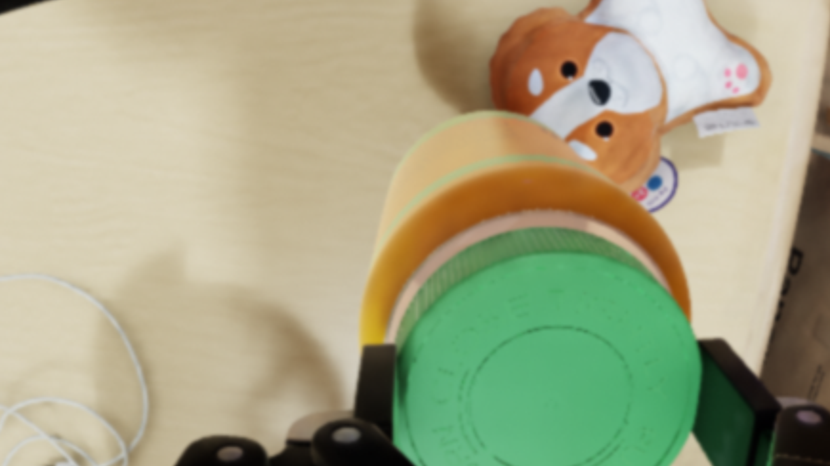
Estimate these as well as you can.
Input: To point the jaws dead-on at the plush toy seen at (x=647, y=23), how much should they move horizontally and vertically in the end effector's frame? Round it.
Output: To center the plush toy seen at (x=647, y=23) on the tool axis, the gripper moves 8 centimetres to the right and 8 centimetres up.
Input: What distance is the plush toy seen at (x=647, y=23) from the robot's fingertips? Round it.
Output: Around 23 centimetres to the plush toy seen at (x=647, y=23).
